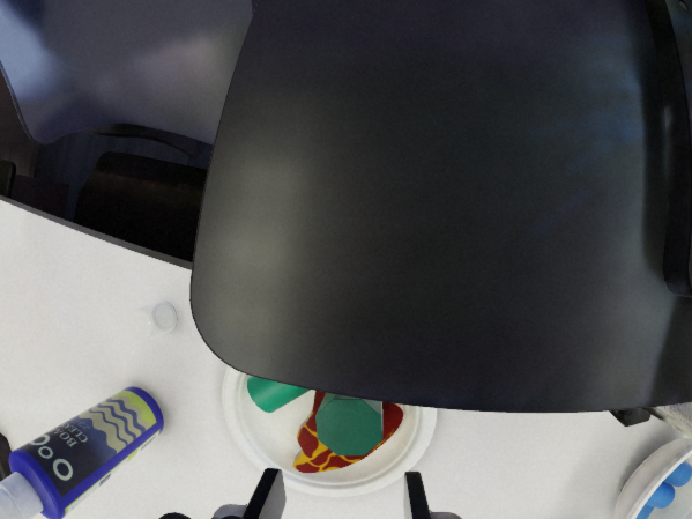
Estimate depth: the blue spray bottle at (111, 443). About 7.2 inches.
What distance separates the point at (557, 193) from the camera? About 3.3 inches.
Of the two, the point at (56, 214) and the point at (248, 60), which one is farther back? The point at (56, 214).
